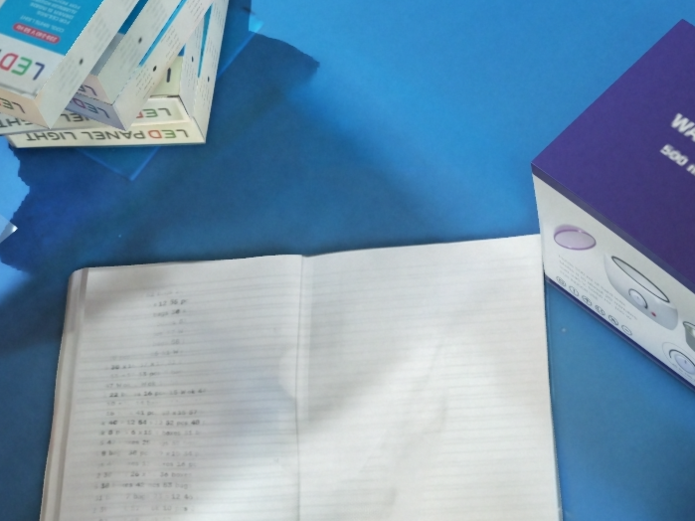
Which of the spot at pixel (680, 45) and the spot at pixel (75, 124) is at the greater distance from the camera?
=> spot at pixel (75, 124)
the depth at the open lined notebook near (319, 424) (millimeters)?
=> 1121
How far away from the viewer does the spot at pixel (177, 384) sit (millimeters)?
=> 1157
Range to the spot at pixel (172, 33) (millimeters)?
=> 1214
